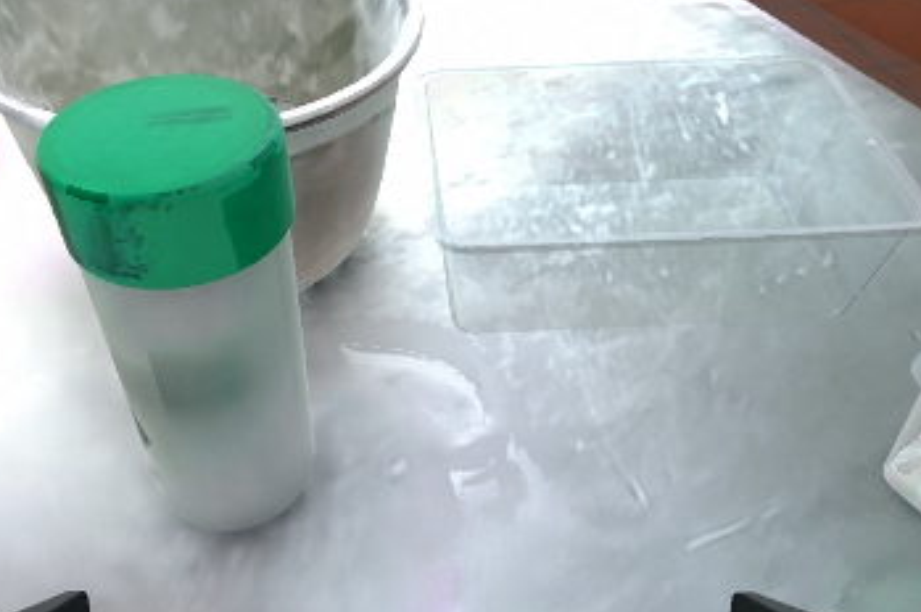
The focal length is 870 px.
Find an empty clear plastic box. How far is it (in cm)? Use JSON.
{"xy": [637, 196], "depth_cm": 43.2}
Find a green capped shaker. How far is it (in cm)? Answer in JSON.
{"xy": [246, 338], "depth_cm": 24.4}
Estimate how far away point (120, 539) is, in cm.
31.0
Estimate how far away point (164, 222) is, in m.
0.203
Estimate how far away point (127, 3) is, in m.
0.412
